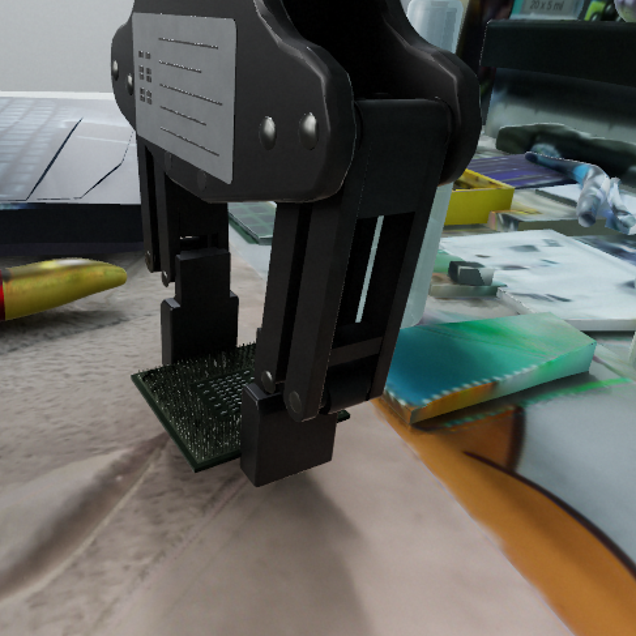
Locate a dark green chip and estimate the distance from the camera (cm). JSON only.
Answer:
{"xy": [208, 434], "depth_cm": 12.6}

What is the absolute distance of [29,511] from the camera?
125mm

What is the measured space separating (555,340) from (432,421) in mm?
58

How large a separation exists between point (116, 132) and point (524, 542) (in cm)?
34.9

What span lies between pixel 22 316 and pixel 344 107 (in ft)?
0.547

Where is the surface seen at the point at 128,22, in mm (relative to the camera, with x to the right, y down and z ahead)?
(-39, -61, 120)

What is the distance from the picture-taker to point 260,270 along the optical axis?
0.261 metres

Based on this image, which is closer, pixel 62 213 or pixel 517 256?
pixel 62 213

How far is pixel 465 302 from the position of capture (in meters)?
0.249

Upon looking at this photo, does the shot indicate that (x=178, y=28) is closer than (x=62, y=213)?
Yes

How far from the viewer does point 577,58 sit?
1.551ft

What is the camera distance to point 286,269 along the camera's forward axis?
9.6 centimetres

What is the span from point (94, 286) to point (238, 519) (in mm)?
108

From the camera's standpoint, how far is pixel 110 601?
0.108 m

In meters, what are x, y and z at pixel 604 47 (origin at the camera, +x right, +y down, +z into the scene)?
(0.205, -0.195, 0.450)

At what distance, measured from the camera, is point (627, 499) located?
153 millimetres

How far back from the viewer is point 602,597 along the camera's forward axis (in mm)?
126

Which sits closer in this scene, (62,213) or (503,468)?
(503,468)

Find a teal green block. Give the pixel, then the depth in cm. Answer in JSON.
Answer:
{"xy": [517, 349], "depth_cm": 20.0}
